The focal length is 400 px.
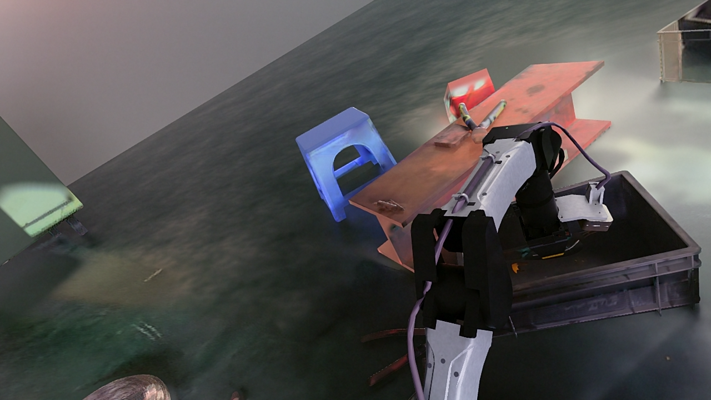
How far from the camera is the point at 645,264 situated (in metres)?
0.570

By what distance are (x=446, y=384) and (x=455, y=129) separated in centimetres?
71.6

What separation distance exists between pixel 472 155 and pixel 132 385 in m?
0.982

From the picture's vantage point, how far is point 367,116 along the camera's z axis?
122.2 centimetres

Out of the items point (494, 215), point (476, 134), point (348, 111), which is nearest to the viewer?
point (494, 215)

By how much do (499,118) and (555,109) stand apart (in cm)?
23.9

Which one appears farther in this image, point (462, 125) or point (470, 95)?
point (470, 95)

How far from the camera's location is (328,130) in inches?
49.68

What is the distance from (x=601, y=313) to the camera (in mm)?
647

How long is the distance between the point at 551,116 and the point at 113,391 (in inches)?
53.22

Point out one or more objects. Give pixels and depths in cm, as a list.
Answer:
- mottled handled cutter [480,131]: 90.5 cm

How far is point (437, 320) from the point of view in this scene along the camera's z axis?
1.464 ft

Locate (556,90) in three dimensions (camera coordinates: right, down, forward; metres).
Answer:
(0.492, -0.269, 0.978)

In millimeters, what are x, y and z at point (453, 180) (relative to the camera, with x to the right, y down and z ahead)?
(207, -41, 844)

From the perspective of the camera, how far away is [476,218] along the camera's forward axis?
1.379ft

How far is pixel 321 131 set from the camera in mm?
1289

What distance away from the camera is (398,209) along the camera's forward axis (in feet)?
2.768

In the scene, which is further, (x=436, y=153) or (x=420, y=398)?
(x=436, y=153)
